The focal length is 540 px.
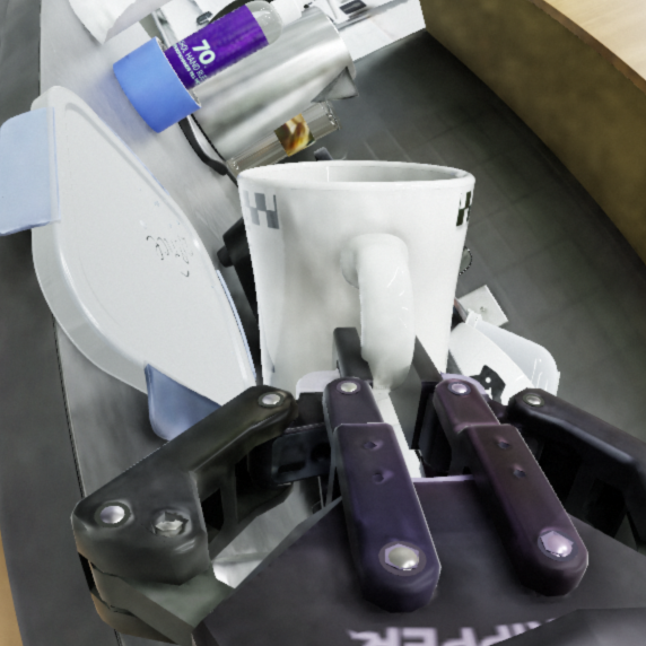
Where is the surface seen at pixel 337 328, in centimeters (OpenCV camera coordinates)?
(0.4, 0.2, 16.5)

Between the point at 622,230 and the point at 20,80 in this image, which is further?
the point at 622,230

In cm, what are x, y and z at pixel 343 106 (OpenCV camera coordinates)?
(4.7, -43.1, 101.1)

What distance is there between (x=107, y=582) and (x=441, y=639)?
0.05 m

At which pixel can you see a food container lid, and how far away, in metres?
(165, 333), 0.224 metres

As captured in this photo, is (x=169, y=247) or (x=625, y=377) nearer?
(x=169, y=247)

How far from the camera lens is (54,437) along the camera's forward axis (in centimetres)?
14.5

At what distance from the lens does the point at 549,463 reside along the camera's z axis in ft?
0.41

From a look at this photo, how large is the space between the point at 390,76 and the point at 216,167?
51.3 centimetres

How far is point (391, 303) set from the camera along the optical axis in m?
0.14

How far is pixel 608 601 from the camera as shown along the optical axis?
0.07 m

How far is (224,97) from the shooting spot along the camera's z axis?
2.044 ft

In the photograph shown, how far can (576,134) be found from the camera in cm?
72.5

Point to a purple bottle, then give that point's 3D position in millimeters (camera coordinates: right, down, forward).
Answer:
(217, 52), at (-91, -247, 438)

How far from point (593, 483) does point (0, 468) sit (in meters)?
0.17

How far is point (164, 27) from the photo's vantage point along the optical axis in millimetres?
1658

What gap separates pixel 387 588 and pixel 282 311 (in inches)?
4.78

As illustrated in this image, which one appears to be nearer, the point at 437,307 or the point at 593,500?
the point at 593,500

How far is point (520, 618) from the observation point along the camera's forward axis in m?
0.07
